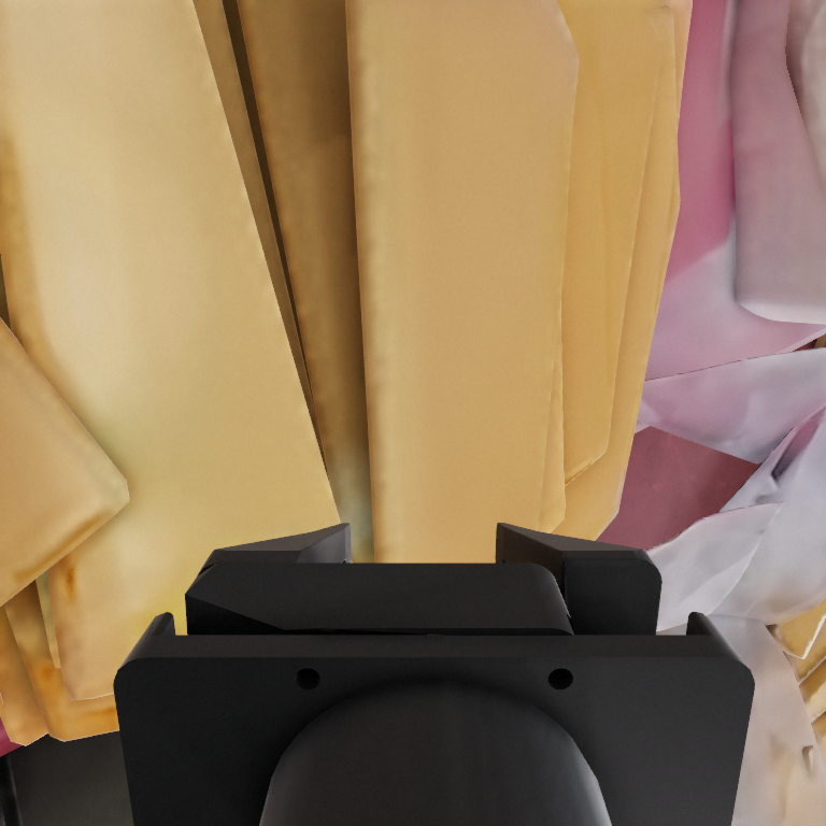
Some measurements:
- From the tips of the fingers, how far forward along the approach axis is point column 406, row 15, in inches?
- 3.6 inches
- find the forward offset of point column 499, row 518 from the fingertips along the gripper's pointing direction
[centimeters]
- 12.7 centimeters
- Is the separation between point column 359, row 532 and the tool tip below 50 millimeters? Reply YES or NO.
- NO
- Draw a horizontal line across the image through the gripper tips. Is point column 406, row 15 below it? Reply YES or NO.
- NO
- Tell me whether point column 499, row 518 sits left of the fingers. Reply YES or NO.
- NO
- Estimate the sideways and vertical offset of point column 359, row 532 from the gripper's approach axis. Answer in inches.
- left 1.2 inches, down 2.0 inches
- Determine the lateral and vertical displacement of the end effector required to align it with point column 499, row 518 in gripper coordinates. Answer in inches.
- right 1.7 inches, down 2.1 inches
